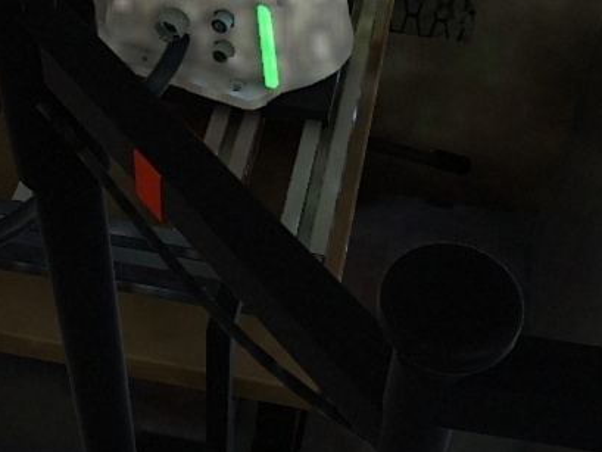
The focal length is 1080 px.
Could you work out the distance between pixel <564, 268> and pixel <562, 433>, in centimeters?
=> 121.0 centimeters.
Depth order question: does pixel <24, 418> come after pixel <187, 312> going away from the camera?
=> Yes.
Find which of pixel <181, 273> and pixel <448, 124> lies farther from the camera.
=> Pixel <448, 124>.
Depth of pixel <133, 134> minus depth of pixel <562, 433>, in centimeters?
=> 7.6 centimeters.
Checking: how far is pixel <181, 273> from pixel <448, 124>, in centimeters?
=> 138.6 centimeters.
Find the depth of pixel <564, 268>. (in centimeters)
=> 144.8 centimeters.
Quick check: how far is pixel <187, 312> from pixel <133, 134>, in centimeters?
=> 44.9 centimeters.
